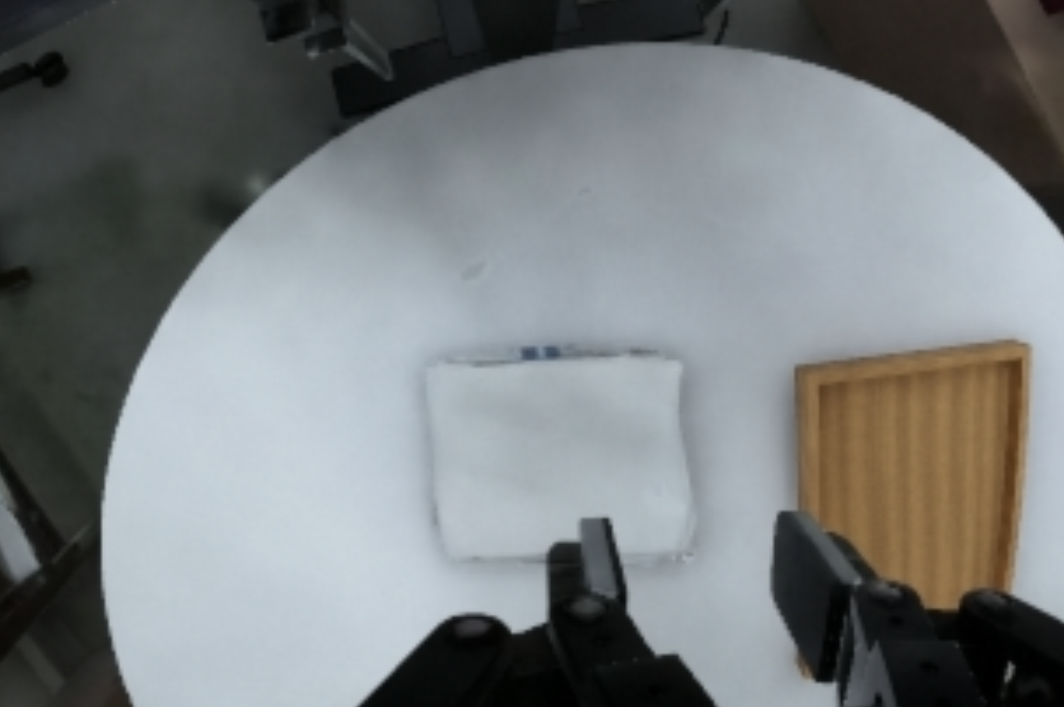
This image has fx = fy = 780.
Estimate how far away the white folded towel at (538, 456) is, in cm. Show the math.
Actual size: about 16.7 cm
Edge pixels: (430, 456), (686, 456)
Size in pixels = 686 - 430 = 256 px
Depth = focal length * actual size / size in pixels = 780 * 16.7 / 256 = 50.9 cm
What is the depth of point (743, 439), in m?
0.518
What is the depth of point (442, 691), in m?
0.098
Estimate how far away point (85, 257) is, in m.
1.210
